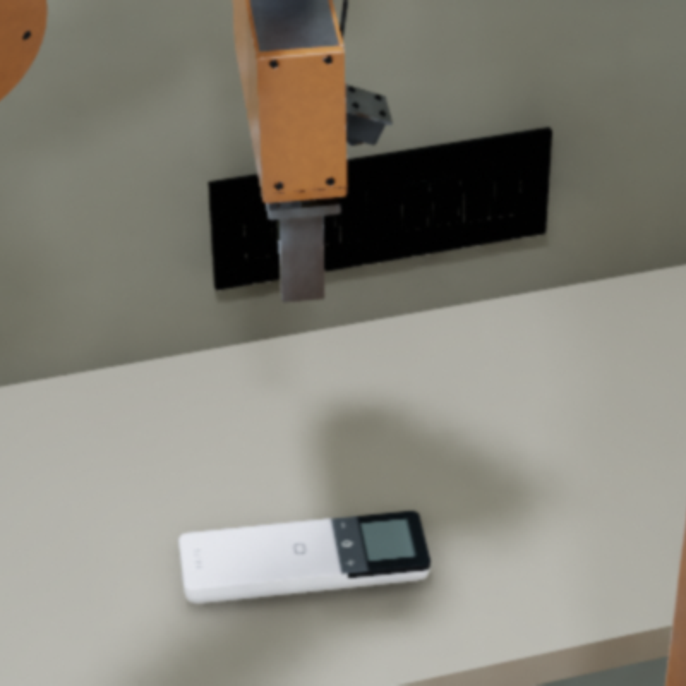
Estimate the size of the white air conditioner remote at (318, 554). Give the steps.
Actual size ~ 16.8 cm
Edge pixels: (182, 569), (426, 543)
Size in pixels = sqrt((426 - 182)**2 + (569 - 543)**2) = 245 px
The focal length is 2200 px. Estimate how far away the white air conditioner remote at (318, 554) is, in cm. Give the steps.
Depth = focal length * actual size / size in pixels = 2200 * 16.8 / 245 = 150.9 cm
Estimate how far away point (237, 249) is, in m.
1.650
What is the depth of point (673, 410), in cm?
165.2
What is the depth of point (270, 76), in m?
1.081
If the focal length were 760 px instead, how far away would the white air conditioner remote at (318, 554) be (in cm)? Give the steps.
Depth = focal length * actual size / size in pixels = 760 * 16.8 / 245 = 52.1 cm
